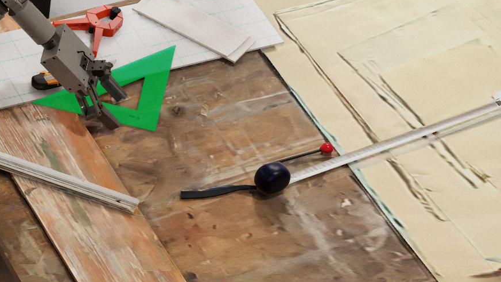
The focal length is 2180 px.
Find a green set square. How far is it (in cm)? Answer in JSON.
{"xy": [159, 62], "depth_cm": 433.4}
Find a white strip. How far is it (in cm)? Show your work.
Position in the image: (217, 35)
Edges: (148, 1), (239, 47)
Apparent size = √((239 - 148)² + (47 - 1)²) = 102 px
Real size ≈ 21.5 cm
Depth = focal length × real size / apparent size = 2180 × 21.5 / 102 = 459.5 cm
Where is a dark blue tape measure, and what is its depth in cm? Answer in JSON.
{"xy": [268, 184], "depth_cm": 409.5}
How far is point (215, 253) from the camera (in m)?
4.006
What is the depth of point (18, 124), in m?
4.166
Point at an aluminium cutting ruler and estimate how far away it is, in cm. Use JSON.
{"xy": [117, 198], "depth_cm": 405.3}
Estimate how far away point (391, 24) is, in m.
4.519
